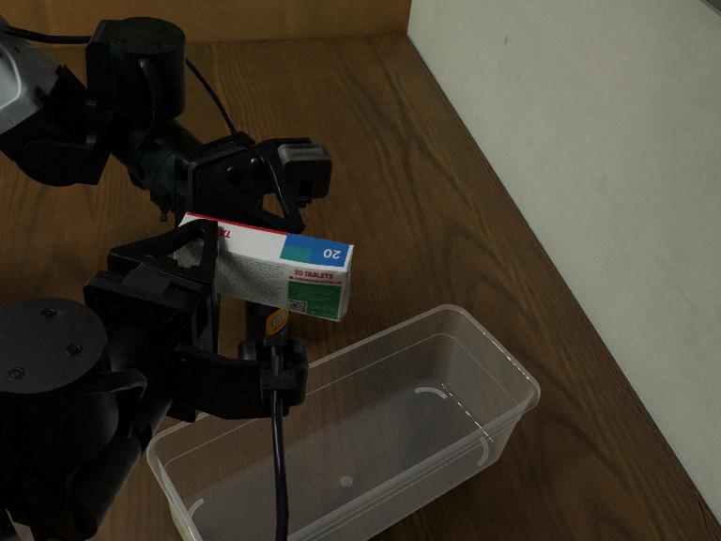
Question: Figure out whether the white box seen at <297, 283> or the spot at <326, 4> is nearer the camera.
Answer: the white box seen at <297, 283>

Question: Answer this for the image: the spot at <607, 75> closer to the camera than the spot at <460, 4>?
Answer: yes

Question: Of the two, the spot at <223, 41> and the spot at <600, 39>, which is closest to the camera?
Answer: the spot at <600, 39>

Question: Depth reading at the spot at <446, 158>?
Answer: 107.7cm

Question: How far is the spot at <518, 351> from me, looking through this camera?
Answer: 82.5cm

